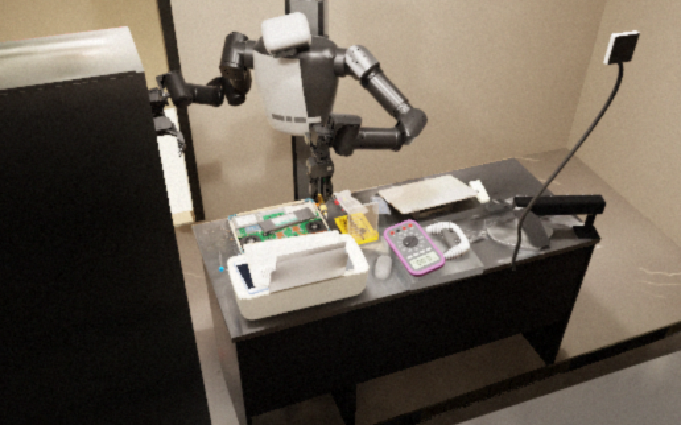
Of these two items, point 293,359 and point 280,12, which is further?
point 280,12

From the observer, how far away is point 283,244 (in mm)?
2145

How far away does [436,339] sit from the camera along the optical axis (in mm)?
2399

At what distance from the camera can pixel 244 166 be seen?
353.9cm

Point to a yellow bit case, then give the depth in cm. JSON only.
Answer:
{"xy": [367, 232], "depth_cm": 232.2}

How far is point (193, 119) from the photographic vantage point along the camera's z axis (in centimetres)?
327.0

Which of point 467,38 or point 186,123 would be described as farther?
point 467,38

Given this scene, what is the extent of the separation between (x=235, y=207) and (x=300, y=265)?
187.4 cm

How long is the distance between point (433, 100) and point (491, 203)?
137.0 cm

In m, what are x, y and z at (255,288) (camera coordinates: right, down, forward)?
(-0.260, 0.232, 1.967)

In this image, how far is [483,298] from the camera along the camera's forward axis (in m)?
2.353

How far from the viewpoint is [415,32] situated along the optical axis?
3.400 metres

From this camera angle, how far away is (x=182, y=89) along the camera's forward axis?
2.430m

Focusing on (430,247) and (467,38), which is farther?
(467,38)

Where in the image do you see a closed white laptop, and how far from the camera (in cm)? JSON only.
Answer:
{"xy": [452, 193], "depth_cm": 248.2}

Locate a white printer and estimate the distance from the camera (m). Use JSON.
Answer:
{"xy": [302, 287], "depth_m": 1.990}

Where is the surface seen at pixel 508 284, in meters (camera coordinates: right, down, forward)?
(0.624, 0.267, 2.356)

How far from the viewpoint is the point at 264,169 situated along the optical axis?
359.3 cm

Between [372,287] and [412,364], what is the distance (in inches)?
18.51

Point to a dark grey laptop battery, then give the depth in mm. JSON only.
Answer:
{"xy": [268, 226], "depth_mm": 2345}

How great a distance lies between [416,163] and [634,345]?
1.643m
